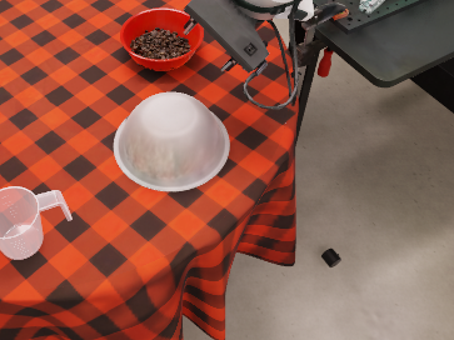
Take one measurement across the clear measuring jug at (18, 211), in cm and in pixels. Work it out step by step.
Physical size ≈ 9.7 cm
Edge pixels: (0, 190), (43, 238)
Apparent size = √((43 − 0)² + (238 − 190)²) = 64 px
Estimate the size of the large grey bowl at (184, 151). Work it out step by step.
Physical size ≈ 17.0 cm
Edge pixels: (135, 181), (208, 108)
Apparent size = √((208 − 135)² + (181 − 108)²) = 103 px
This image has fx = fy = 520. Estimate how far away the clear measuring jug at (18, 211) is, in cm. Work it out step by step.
Depth = focal length × physical size ÷ apparent size = 520 × 9.7 ÷ 64 = 78.8 cm
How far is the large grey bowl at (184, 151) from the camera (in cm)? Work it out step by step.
Depth = focal length × physical size ÷ apparent size = 520 × 17.0 ÷ 103 = 85.8 cm
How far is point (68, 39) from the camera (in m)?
1.101
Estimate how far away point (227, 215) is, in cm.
80.7
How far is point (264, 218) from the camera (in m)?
1.009
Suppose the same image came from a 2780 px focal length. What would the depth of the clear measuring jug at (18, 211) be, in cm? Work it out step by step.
Depth = focal length × physical size ÷ apparent size = 2780 × 9.7 ÷ 64 = 421.3 cm
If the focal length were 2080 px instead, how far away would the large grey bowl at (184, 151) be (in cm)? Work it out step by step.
Depth = focal length × physical size ÷ apparent size = 2080 × 17.0 ÷ 103 = 343.3 cm
